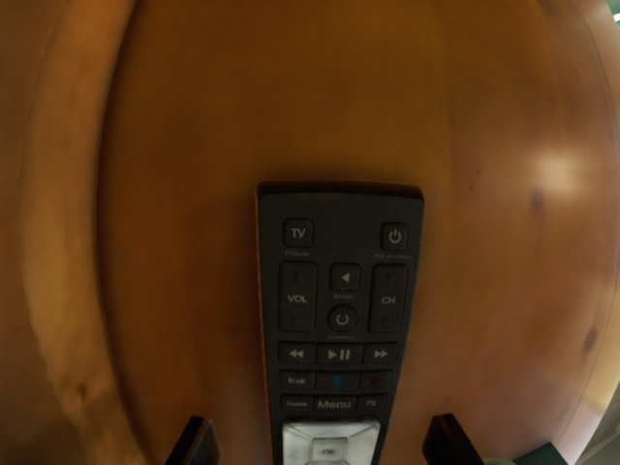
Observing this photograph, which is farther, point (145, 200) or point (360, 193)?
point (145, 200)

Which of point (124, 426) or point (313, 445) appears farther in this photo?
point (124, 426)

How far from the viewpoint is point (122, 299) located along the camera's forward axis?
10.5 cm

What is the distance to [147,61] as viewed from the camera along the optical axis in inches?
3.79

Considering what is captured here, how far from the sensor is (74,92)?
0.073m

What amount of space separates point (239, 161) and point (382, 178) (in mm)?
54

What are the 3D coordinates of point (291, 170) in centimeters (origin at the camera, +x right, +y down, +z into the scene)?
(-0.7, -2.3, 10.1)

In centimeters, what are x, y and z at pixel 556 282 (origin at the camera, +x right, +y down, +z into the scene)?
(13.1, 2.7, 10.5)

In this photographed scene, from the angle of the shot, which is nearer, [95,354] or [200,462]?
[200,462]

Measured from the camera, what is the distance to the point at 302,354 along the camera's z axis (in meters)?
0.076

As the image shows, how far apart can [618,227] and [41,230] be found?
1.006 ft

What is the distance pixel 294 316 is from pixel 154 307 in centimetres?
7.0

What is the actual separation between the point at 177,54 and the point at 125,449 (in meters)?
0.201

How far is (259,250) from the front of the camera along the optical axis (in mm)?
76

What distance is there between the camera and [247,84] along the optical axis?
0.098 m

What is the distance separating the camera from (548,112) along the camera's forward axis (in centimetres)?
9.8

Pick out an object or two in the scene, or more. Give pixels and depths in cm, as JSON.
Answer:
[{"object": "black remote", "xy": [315, 376], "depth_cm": 7.7}]

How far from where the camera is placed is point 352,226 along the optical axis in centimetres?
7.5
